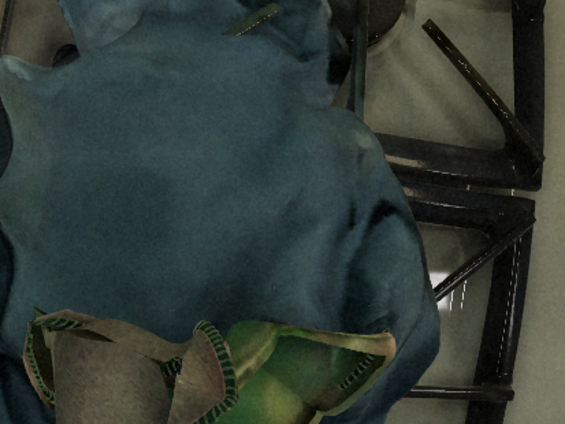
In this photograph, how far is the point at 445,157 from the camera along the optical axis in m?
0.35

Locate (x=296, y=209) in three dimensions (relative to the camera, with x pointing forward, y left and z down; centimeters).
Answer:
(25.1, -0.5, -0.1)

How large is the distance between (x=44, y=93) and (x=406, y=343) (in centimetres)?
17.2

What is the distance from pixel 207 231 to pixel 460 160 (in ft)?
0.57

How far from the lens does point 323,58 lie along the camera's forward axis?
312 millimetres

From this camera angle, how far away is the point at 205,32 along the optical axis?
30.3 cm

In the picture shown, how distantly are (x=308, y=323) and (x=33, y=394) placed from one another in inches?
5.33

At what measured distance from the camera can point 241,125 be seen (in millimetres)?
247

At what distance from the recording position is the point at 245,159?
0.24m

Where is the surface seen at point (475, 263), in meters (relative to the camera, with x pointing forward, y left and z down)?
(0.331, -0.104, 0.028)

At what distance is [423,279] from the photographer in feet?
0.86

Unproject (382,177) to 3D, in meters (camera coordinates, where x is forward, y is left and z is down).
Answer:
(0.295, -0.047, -0.016)

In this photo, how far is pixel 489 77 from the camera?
1.241 feet

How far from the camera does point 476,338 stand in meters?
0.37

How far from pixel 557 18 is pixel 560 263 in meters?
0.15

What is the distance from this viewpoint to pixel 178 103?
0.752 feet
